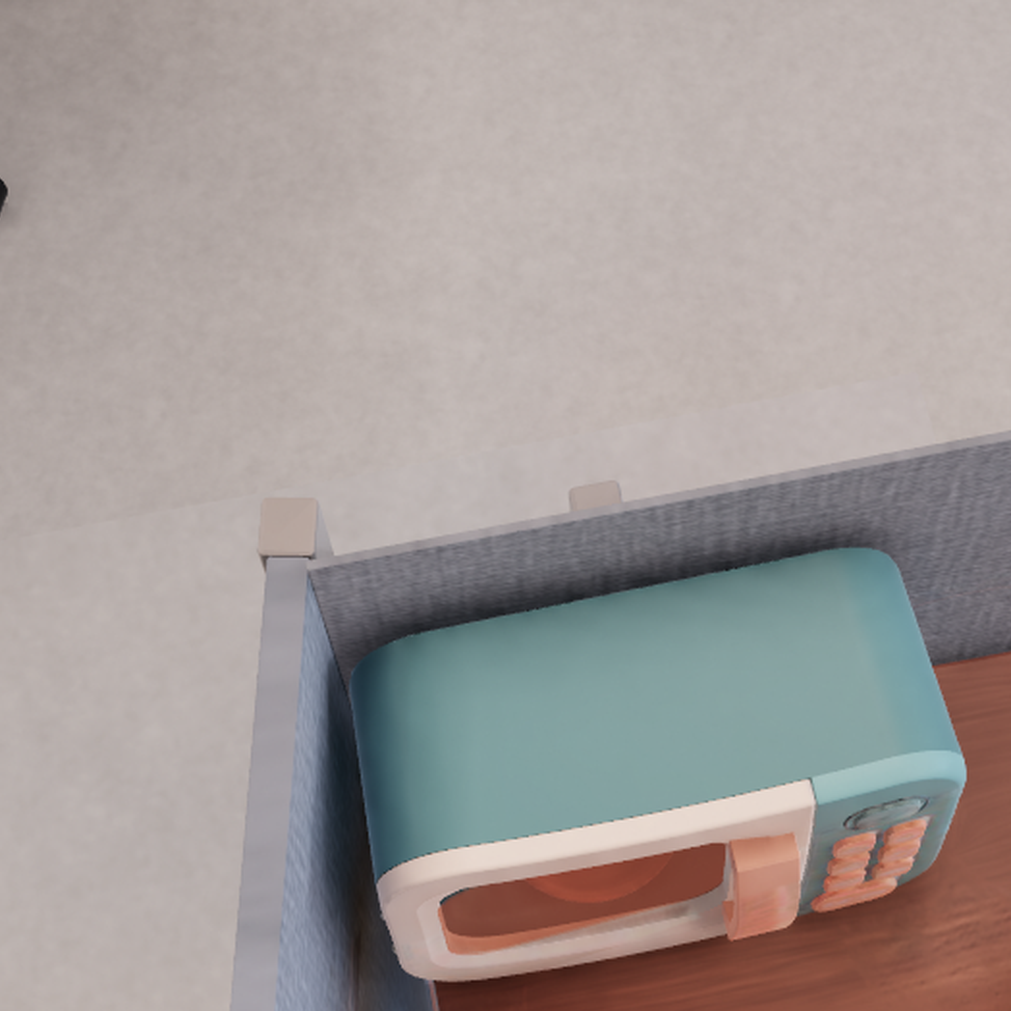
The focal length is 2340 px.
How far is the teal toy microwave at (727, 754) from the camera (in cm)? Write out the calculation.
Actual size ≈ 22.5 cm
Edges: (368, 828), (947, 710)
Size in pixels = √((947 - 368)² + (828 - 710)²) = 591 px
Distance from the camera = focal length × actual size / size in pixels = 2340 × 22.5 / 591 = 89.1 cm
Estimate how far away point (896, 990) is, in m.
1.006
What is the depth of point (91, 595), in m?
1.872
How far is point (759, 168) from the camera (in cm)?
198.9
